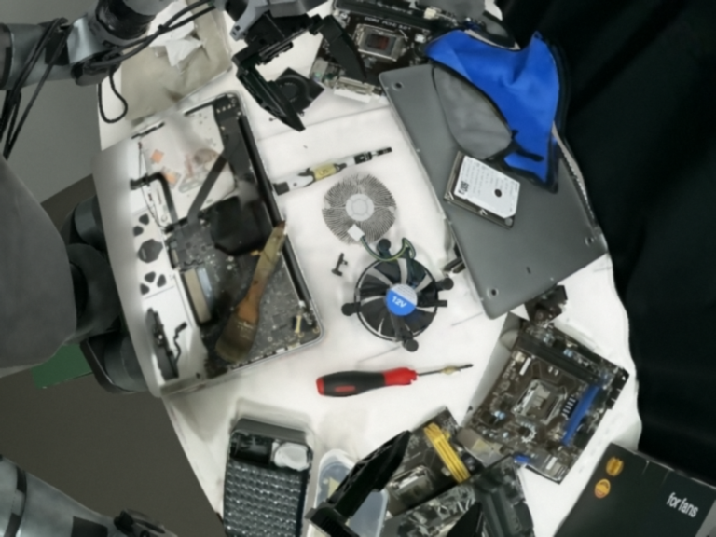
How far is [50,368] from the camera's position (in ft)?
2.099

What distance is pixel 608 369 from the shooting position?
445 millimetres

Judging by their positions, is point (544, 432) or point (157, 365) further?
point (544, 432)

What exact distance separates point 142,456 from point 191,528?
1.086ft

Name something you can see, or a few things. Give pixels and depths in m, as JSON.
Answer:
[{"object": "silver round finned heatsink", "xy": [377, 201], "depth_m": 0.434}, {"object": "black screwdriver bit case", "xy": [283, 454], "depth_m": 0.368}, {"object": "black motherboard", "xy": [543, 396], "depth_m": 0.431}, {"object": "black cpu cooler fan", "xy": [396, 316], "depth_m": 0.395}, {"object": "red handled screwdriver", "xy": [362, 384], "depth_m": 0.400}, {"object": "gray laptop bottom cover", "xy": [529, 258], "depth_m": 0.424}]

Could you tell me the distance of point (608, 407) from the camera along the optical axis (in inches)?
17.48

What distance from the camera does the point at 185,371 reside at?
40.3 cm

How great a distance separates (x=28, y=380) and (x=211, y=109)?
1463mm

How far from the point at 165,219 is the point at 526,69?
0.517m

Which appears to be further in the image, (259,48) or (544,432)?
(544,432)

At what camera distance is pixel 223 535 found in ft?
3.443

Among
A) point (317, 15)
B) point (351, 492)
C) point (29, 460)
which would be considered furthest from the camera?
point (29, 460)

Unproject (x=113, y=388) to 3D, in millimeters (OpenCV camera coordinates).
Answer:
(-363, 178, 444)

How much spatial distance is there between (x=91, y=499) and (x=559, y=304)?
5.593 feet

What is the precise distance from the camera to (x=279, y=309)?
16.33 inches

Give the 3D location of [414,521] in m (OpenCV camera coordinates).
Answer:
(0.075, 0.335, 0.405)

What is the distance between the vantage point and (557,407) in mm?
440

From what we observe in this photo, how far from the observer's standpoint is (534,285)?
42.1 cm
